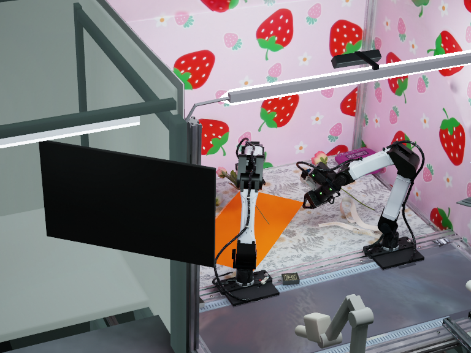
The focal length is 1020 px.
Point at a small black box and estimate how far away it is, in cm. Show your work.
Location: (290, 279)
Edge pixels: (281, 279), (299, 278)
Span in the image = sqrt((299 - 281)^2 + (279 - 278)^2) = 18 px
Physical span: about 6.5 cm
Distance from the camera = focal length * physical span / span in the image = 1020 * 6.5 / 18 = 368.3 cm
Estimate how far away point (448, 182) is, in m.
4.003
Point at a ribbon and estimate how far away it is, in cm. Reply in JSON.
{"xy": [354, 228], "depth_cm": 401.5}
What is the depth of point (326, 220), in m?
4.086
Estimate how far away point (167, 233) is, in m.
2.969
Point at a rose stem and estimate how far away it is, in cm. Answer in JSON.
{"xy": [221, 171], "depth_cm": 420.3}
